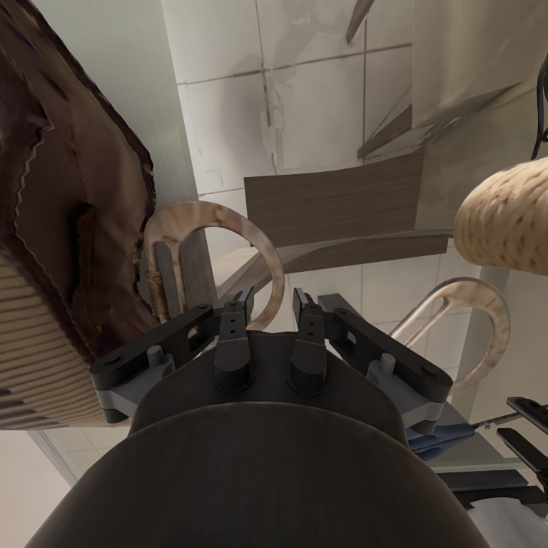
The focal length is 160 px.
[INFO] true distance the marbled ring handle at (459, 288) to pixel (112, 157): 34 cm
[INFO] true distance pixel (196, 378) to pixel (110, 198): 17 cm
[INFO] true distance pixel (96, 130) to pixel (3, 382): 17 cm
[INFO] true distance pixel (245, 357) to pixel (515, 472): 58 cm
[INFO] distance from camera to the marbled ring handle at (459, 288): 17 cm
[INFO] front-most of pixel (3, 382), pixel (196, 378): pixel (196, 378)
